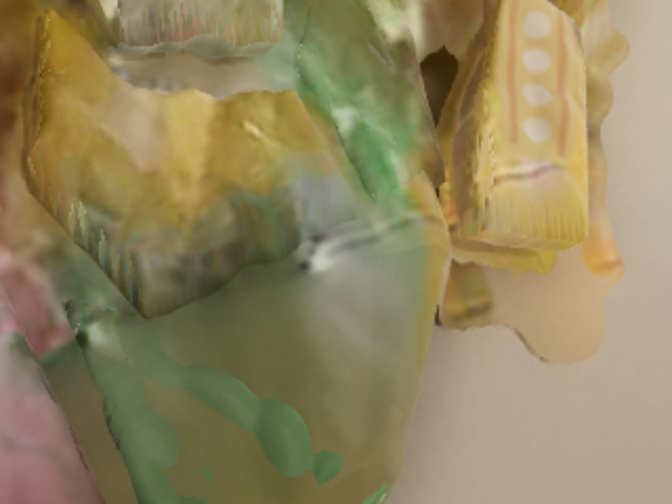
Q: Between the green wrapped sweet at x=232, y=406 and the yellow wrapped sweet at x=511, y=72, which is at greater depth?
A: The yellow wrapped sweet, I'd say.
Q: How far off is pixel x=221, y=106 from whoever took this picture?
A: Roughly 16.1 centimetres from the viewpoint.
Q: Give me the range from the camera to pixel x=250, y=379.
A: Approximately 15.4 centimetres.
Q: which of pixel x=444, y=145 and pixel x=7, y=185 does the camera see from farther away
A: Probably pixel x=444, y=145.
Q: what depth is pixel x=259, y=395 at
A: 15.4 centimetres from the camera.
